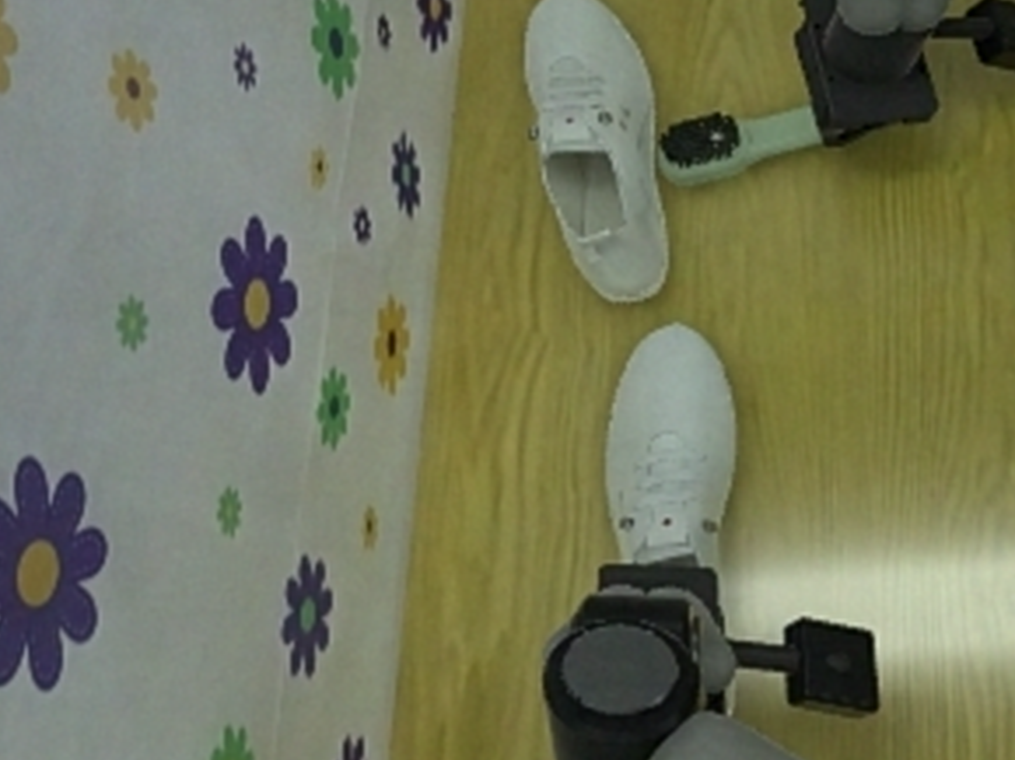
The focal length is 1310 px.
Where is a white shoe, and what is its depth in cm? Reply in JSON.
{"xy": [652, 453], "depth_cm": 83.0}
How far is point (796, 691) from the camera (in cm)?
65.9
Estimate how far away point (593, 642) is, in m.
0.547
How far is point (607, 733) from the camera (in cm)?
51.2
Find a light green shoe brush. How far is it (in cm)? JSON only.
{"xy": [705, 141], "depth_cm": 92.2}
